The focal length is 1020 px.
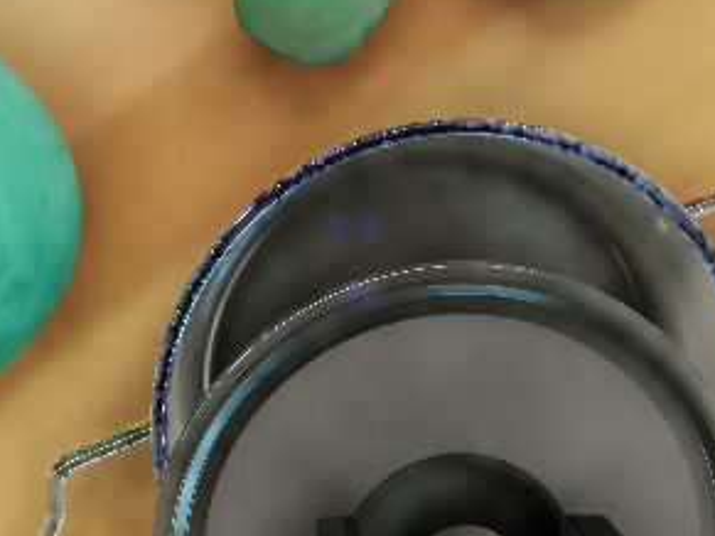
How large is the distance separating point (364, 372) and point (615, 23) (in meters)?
0.081

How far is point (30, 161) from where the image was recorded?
14.2 cm

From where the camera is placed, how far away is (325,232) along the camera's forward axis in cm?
18.8

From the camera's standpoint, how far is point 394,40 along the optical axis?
7.29 inches

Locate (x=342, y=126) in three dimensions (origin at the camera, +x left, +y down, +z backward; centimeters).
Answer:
(0.3, -2.6, -18.7)

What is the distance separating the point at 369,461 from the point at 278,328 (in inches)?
1.02

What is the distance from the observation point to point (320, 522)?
0.154m

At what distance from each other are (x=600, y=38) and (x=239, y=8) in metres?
0.069

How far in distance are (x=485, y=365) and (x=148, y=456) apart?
7.1 cm

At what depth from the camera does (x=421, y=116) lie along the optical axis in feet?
0.617

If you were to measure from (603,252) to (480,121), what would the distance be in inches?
1.96

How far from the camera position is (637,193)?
0.539 feet

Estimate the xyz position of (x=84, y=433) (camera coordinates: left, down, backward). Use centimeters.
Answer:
(5.3, 3.2, -19.2)

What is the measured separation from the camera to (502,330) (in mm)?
163

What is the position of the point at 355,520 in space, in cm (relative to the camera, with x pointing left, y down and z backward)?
(0.1, 3.8, -15.5)

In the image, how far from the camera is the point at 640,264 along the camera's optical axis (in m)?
0.193

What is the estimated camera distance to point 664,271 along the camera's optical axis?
18.9cm

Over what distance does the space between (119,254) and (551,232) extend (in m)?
0.081
